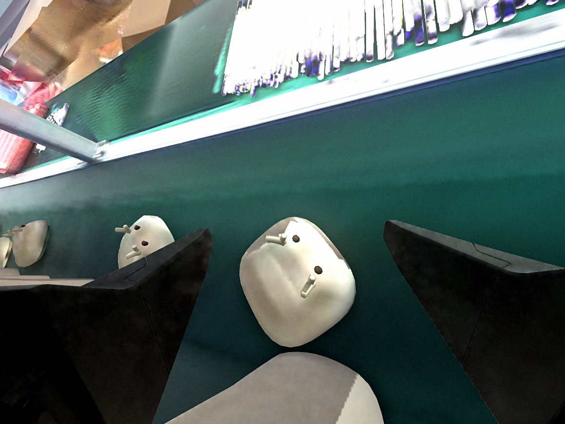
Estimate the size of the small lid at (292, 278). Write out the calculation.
Real size ≈ 9.8 cm
Edges: (261, 235), (329, 329)
Size in pixels = √((329 − 261)² + (329 − 235)²) = 116 px
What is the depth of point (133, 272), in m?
0.066
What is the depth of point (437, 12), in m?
0.216
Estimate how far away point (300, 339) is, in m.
0.187
